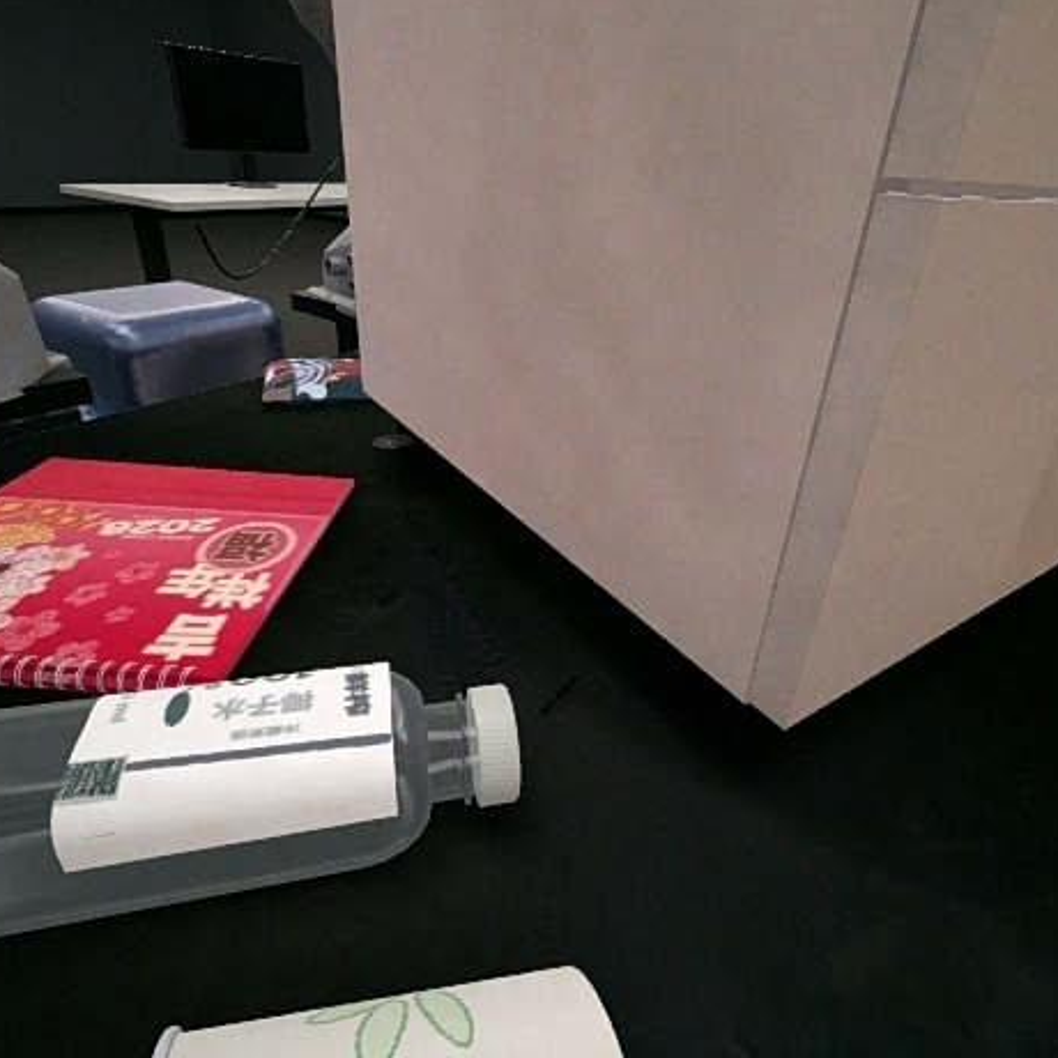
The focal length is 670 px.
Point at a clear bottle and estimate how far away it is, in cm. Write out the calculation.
Pixel: (175, 819)
Edge pixels: (126, 692), (166, 905)
Size in pixels = √((166 − 126)² + (905 − 692)²) = 217 px
Real size ≈ 6.4 cm
Depth = focal length × real size / size in pixels = 670 × 6.4 / 217 = 19.8 cm
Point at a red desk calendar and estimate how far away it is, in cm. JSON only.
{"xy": [12, 578], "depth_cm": 33.3}
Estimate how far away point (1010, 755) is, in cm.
28.1
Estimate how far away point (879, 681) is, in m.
0.317
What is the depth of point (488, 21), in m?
0.271
